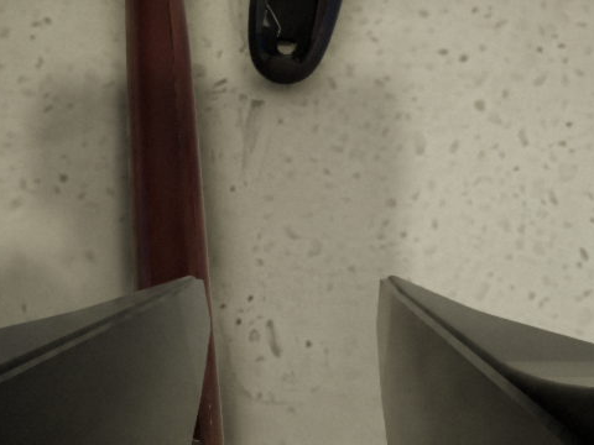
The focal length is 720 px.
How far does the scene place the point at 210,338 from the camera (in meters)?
0.190

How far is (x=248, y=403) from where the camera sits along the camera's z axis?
0.633ft

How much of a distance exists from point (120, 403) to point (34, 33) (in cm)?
18.5

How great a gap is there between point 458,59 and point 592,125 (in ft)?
0.131

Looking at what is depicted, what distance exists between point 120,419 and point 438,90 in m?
0.150

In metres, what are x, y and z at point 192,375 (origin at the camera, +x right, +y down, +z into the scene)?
(-0.014, 0.021, 0.100)

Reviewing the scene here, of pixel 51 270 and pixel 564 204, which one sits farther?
pixel 51 270

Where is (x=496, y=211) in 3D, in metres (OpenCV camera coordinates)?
(0.053, -0.003, 0.188)

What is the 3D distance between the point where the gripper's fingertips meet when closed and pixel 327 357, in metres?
0.084

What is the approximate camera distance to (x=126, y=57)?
20.7 centimetres

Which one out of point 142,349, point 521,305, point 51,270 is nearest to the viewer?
point 142,349

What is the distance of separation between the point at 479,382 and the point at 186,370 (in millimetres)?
56

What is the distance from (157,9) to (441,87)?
0.278 ft

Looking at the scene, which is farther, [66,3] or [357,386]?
[66,3]

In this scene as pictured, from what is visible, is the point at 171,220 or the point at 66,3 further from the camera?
the point at 66,3

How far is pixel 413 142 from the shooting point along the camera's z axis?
0.643 ft

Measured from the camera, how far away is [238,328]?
197 millimetres

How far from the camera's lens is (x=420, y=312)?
0.239ft

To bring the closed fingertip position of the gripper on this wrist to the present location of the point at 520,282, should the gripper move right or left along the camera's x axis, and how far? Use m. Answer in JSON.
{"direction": "right", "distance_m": 0.059}

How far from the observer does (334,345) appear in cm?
19.1

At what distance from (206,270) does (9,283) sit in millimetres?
62

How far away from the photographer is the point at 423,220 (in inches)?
7.55

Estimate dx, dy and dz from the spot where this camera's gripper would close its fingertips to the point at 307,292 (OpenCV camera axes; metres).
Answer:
(0.004, 0.007, 0.084)

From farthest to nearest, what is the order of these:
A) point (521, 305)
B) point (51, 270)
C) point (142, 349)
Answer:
point (51, 270)
point (521, 305)
point (142, 349)

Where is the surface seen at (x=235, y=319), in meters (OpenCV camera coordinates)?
(-0.017, 0.027, 0.197)

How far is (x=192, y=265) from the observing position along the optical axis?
0.192 metres

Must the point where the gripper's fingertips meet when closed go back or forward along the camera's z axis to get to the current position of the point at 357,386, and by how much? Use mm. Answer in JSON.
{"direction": "forward", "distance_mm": 77}
